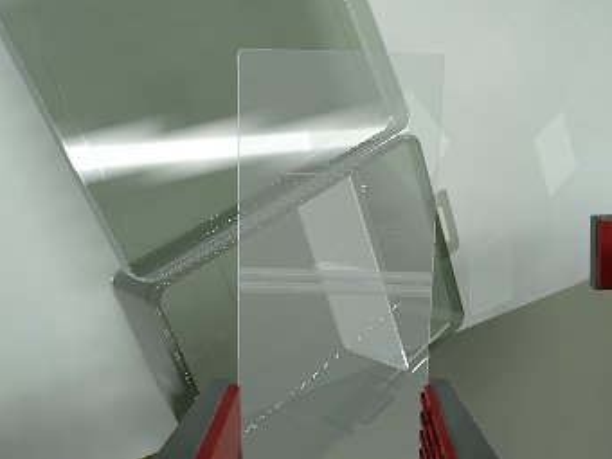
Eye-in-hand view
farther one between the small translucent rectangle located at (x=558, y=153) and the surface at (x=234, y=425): the small translucent rectangle located at (x=558, y=153)
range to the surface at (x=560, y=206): 51.7 centimetres
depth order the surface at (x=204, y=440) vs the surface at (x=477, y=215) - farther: the surface at (x=477, y=215)
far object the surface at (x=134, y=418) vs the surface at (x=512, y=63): the surface at (x=512, y=63)
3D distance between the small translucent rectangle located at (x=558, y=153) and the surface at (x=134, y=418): 37.8 centimetres
